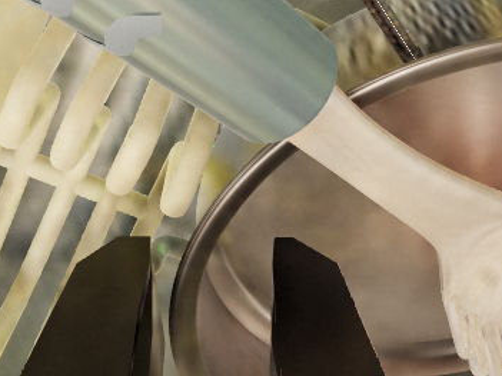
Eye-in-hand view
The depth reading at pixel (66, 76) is 6 inches.
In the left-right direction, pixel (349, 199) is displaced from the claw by 1 inch to the right.
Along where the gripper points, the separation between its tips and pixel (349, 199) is 1 inch.
